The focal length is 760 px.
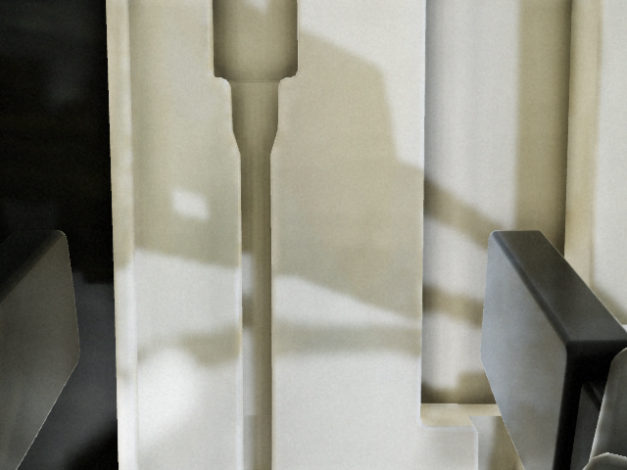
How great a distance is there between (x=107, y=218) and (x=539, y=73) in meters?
0.080

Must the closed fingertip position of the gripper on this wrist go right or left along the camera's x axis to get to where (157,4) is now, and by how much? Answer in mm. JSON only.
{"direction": "left", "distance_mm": 19}

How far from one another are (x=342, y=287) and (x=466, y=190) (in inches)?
1.16

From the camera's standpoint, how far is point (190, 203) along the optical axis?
0.120 m

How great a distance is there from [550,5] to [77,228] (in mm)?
91

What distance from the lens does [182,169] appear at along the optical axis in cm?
12.0

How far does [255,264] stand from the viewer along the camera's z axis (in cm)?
12.7

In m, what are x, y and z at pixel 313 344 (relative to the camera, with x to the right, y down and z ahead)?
(0.000, 0.018, 0.123)

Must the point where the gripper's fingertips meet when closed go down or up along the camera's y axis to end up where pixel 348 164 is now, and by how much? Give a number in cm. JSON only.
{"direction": "up", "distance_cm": 1.8}

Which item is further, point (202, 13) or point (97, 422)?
point (97, 422)

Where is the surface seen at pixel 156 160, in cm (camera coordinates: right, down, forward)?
(-2.5, -1.2, 12.0)

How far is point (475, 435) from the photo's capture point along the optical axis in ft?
0.408

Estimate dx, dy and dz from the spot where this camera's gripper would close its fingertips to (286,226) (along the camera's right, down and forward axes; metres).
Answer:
(0.001, -0.009, 0.003)

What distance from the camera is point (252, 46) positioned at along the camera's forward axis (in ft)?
0.411

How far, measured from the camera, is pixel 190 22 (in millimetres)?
118

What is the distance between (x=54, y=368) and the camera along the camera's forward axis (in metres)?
0.104

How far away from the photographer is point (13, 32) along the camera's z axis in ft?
0.435

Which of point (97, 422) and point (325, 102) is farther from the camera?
point (97, 422)

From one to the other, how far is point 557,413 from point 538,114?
6.7 cm

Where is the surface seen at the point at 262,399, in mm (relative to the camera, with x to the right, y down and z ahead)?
(-9, 28, 129)

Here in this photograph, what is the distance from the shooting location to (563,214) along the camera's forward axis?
13.3 cm

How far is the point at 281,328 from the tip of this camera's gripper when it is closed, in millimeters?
9

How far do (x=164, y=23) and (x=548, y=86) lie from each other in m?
0.066

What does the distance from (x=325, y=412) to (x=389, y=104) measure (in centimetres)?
5.1
